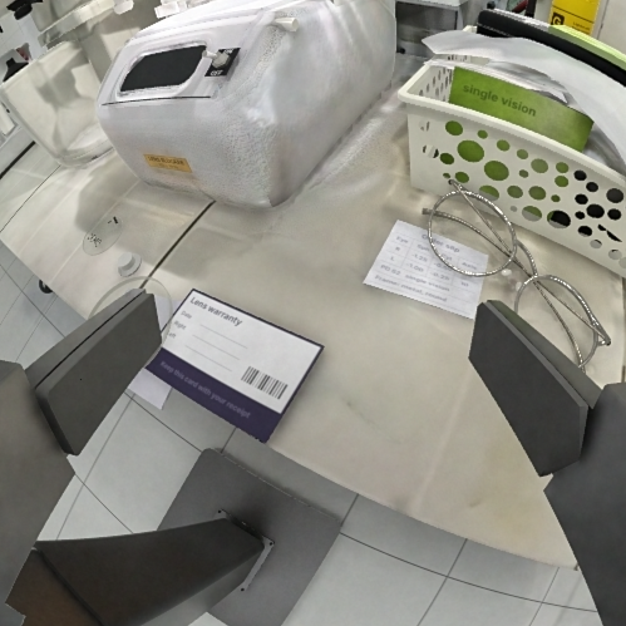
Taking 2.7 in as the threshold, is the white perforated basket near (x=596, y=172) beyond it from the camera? Yes
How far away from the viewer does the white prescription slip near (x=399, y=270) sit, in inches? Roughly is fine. 7 in
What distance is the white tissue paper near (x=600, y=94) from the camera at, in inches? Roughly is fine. 5 in
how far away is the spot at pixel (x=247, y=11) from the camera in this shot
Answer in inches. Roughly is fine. 5 in
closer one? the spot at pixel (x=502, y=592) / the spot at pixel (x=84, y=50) The spot at pixel (x=84, y=50)
